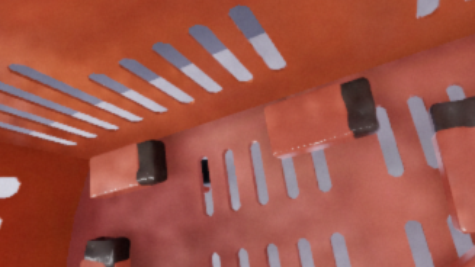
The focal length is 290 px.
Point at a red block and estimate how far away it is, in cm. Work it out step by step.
Position in the image: (320, 121)
Edges: (268, 132), (374, 104)
Size in pixels = √((374 − 268)² + (132 − 104)²) = 110 px
Physical size ≈ 4.2 cm
Distance = focal length × physical size ÷ size in pixels = 290 × 4.2 ÷ 110 = 11.1 cm
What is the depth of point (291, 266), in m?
0.117
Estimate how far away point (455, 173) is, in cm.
9.2
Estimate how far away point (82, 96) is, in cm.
26.4
